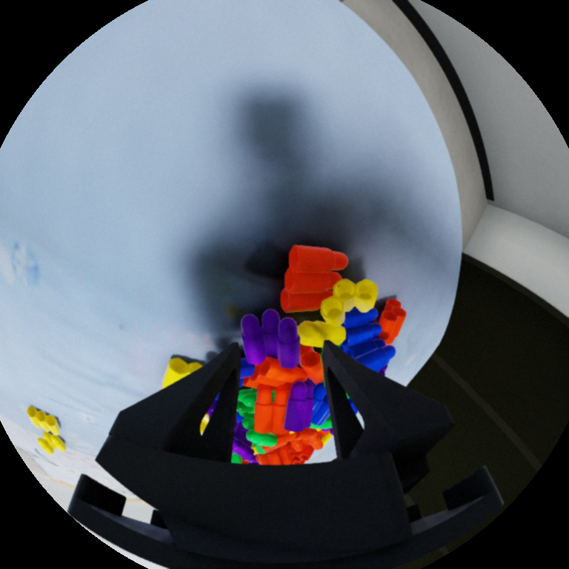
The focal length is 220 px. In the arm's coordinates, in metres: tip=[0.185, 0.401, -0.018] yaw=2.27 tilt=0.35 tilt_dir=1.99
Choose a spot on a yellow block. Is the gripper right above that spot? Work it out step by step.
Yellow block: at (347, 301)
Going straight down, the gripper lands at: (268, 324)
Gap right in the picture ≈ 0.049 m
Gap up in the picture ≈ 0.012 m
Picture right, in the arm's axes = (cos(yaw), sin(yaw)) = (cos(2.27), sin(2.27)) = (-0.644, 0.765)
Picture up, in the arm's axes = (-sin(yaw), cos(yaw)) = (-0.765, -0.644)
Move = gap right · picture right + gap up · picture up = 0.049 · (-0.644, 0.765) + 0.012 · (-0.765, -0.644) = (-0.041, 0.030) m
Target = tip + move = (0.185, 0.401) + (-0.041, 0.030) = (0.144, 0.431) m
Length of the move = √((-0.041)² + 0.030²) = 0.051 m
Lined up (within 0.02 m)? 0.051 ≥ 0.02, so no
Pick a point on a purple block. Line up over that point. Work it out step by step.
Purple block: at (261, 341)
Going straight down, the gripper lands at: (268, 324)
Gap right in the picture ≈ -0.005 m
Gap up in the picture ≈ -0.013 m
Picture right, in the arm's axes = (cos(yaw), sin(yaw)) = (cos(2.27), sin(2.27)) = (-0.644, 0.765)
Picture up, in the arm's axes = (-sin(yaw), cos(yaw)) = (-0.765, -0.644)
Move = gap right · picture right + gap up · picture up = -0.005 · (-0.644, 0.765) + (-0.013) · (-0.765, -0.644) = (0.013, 0.005) m
Target = tip + move = (0.185, 0.401) + (0.013, 0.005) = (0.198, 0.406) m
Length of the move = √(0.013² + 0.005²) = 0.014 m
Lined up before the move (within 0.02 m)? 0.014 < 0.02, so yes
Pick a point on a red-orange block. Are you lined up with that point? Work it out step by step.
Red-orange block: at (304, 262)
Going straight down, the gripper lands at: (268, 324)
Gap right in the picture ≈ 0.022 m
Gap up in the picture ≈ 0.039 m
Picture right, in the arm's axes = (cos(yaw), sin(yaw)) = (cos(2.27), sin(2.27)) = (-0.644, 0.765)
Picture up, in the arm's axes = (-sin(yaw), cos(yaw)) = (-0.765, -0.644)
Move = gap right · picture right + gap up · picture up = 0.022 · (-0.644, 0.765) + 0.039 · (-0.765, -0.644) = (-0.044, -0.008) m
Target = tip + move = (0.185, 0.401) + (-0.044, -0.008) = (0.141, 0.393) m
Length of the move = √((-0.044)² + (-0.008)²) = 0.045 m
Lined up (within 0.02 m)? 0.045 ≥ 0.02, so no
